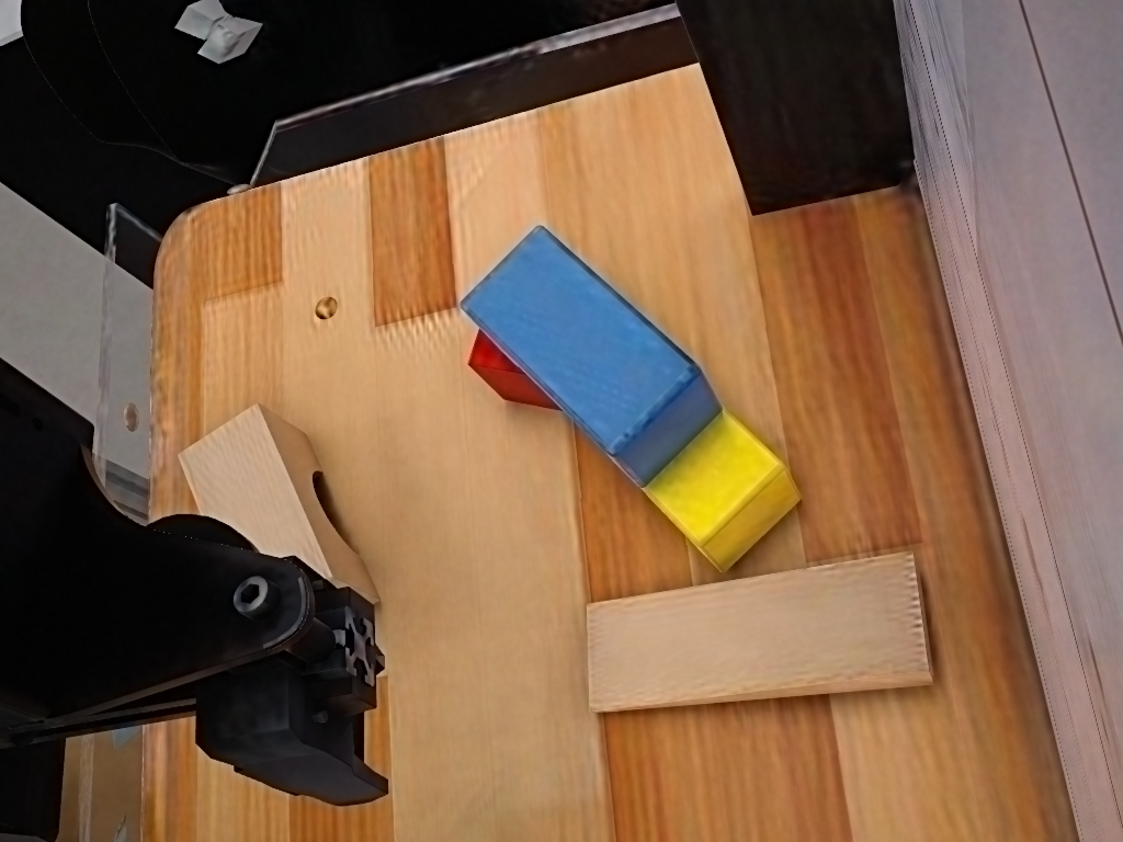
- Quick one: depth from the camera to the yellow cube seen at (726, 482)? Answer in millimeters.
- The depth is 313 mm.
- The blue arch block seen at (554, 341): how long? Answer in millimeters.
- Roughly 65 mm at its longest.
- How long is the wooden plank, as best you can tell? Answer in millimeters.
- I'd guess 89 mm.
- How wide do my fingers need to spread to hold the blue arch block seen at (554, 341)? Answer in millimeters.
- 29 mm or so.
